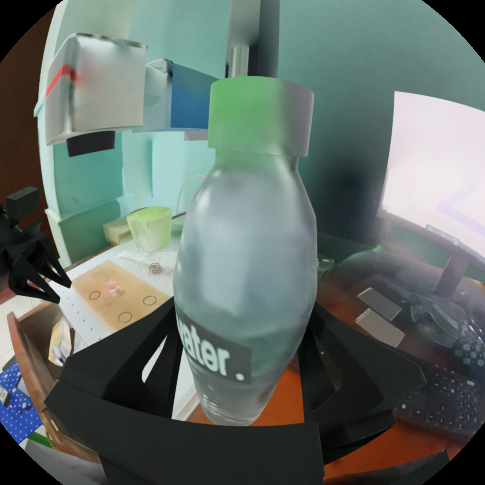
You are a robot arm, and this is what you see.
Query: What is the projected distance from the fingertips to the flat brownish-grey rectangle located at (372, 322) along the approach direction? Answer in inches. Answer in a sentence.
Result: Along the tool axis, the flat brownish-grey rectangle located at (372, 322) sits beyond the tool tip by 4.4 in.
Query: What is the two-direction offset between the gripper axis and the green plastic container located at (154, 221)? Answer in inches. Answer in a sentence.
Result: Aligning the claw with the green plastic container located at (154, 221) in the tool frame takes 7.1 in to the left and 2.8 in down.
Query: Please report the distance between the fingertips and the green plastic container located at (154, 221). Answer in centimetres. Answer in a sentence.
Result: The green plastic container located at (154, 221) lies roughly 33.9 cm from the fingertips.
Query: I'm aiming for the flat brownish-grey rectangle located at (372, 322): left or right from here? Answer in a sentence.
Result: The lateral correction needed for the flat brownish-grey rectangle located at (372, 322) is to the right.
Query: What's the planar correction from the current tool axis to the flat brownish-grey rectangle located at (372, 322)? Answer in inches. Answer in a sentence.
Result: The sideways and vertical offset from the gripper's axis to the flat brownish-grey rectangle located at (372, 322) is 9.0 in to the right and 7.3 in down.
